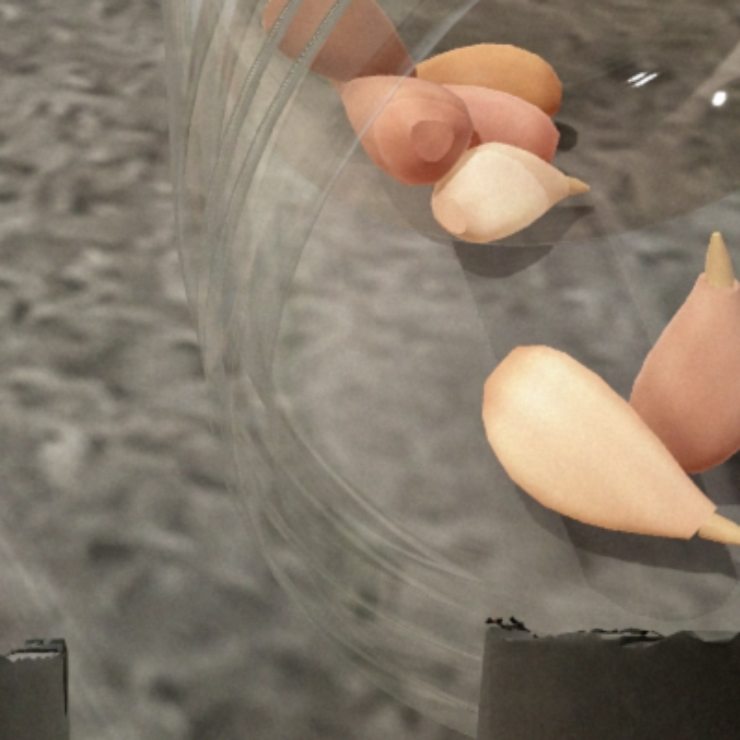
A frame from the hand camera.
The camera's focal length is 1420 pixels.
[INFO] lateral and vertical fingertip move to the garlic clove near (407, 134): right 0.9 inches; up 1.3 inches
[INFO] lateral and vertical fingertip move to the spot at (729, 286): right 2.0 inches; up 0.8 inches
[INFO] lateral and vertical fingertip move to the spot at (718, 312): right 1.9 inches; up 0.7 inches
